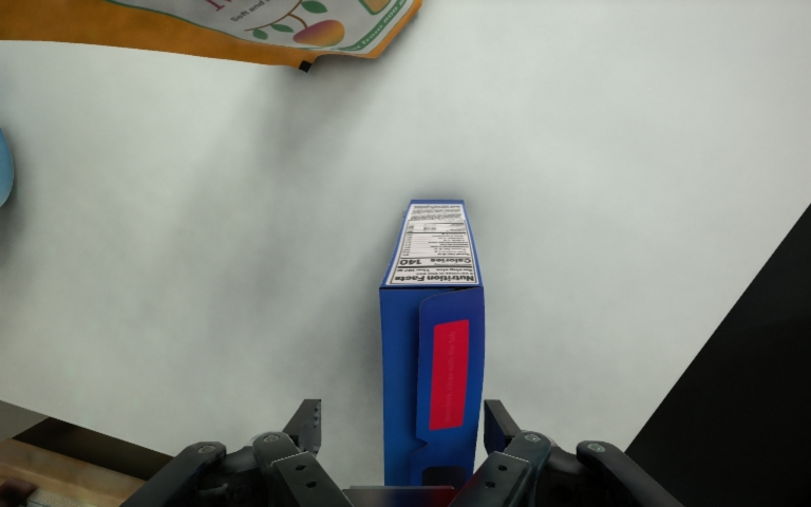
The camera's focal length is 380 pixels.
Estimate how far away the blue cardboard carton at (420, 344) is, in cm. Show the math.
Physical size ≈ 4.0 cm
Opposite edges: (382, 344), (484, 344)
Size in pixels = 484 − 382 = 102 px
Distance from the camera = focal length × physical size / size in pixels = 380 × 4.0 / 102 = 14.9 cm
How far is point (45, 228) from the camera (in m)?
0.322
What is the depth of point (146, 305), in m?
0.339
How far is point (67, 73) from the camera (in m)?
0.272
